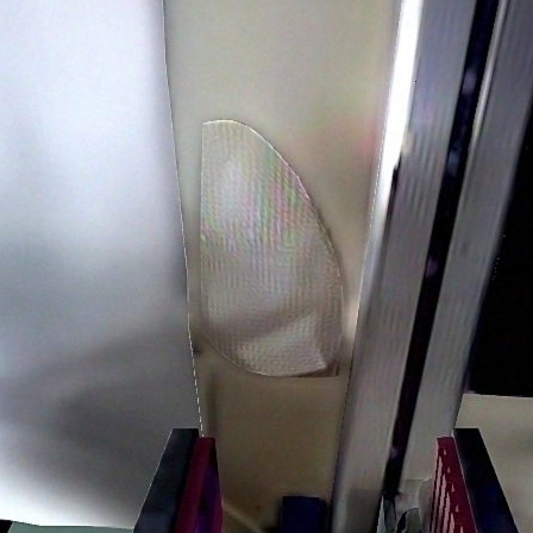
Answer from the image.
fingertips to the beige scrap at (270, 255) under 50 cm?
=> Yes.
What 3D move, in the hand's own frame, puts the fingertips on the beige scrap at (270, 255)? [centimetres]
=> left: 3.2, down: 9.2, forward: 26.6
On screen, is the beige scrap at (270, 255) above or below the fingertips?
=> Above.
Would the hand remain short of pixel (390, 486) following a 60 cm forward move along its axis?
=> No.
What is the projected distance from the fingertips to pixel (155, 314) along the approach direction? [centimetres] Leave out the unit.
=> 27.6
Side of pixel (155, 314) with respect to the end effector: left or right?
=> left
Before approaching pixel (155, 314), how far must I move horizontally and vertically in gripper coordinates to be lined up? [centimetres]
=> left: 10.9, down: 13.9
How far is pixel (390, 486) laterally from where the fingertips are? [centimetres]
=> right: 4.9
